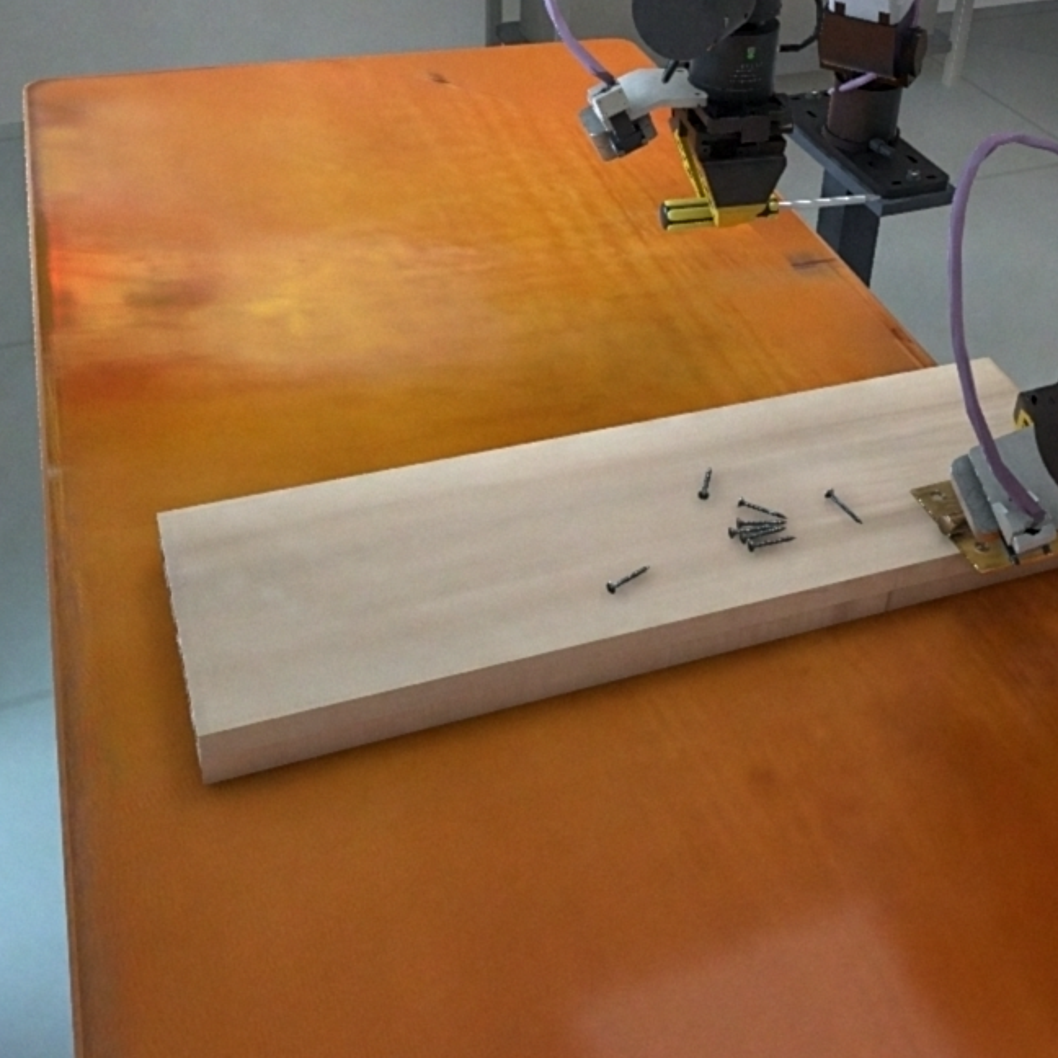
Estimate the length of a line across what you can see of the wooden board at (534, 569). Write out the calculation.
True span ≈ 42.0 cm
Endpoints: (179, 636), (915, 498)
Apparent span = sqrt((915 - 179)^2 + (636 - 498)^2) = 749 px
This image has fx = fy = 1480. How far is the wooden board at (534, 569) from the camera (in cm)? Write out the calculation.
Depth = focal length * true span / apparent span = 1480 * 42.0 / 749 = 83.0 cm
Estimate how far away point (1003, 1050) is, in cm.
63.5
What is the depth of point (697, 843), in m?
0.710
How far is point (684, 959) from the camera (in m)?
0.659
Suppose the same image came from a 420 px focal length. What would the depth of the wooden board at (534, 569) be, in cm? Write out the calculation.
Depth = focal length * true span / apparent span = 420 * 42.0 / 749 = 23.6 cm
